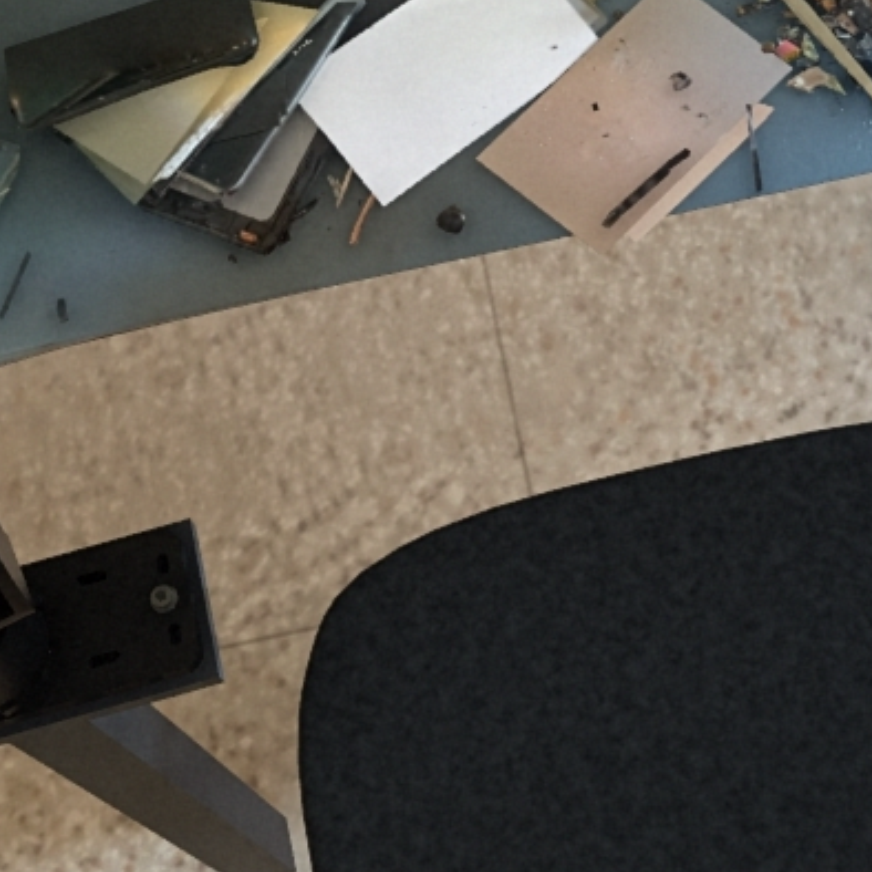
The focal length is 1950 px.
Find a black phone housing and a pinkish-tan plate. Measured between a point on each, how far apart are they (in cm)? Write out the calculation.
Black phone housing: at (189, 32), depth ≈ 106.3 cm
Pinkish-tan plate: at (587, 171), depth ≈ 102.5 cm
Difference in the image plane ≈ 22.8 cm
Depth difference = 106.3 - 102.5 = 3.8 cm
Straight-line distance = √(difference in the image plane² + depth difference²) = √(22.8² + 3.8²) = 23.1 cm
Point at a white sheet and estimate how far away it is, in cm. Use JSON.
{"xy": [401, 113], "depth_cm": 105.0}
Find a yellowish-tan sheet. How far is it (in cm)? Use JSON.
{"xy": [242, 82], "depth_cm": 105.3}
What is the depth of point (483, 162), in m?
1.035
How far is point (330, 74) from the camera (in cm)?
105.9
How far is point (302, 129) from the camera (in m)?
1.049
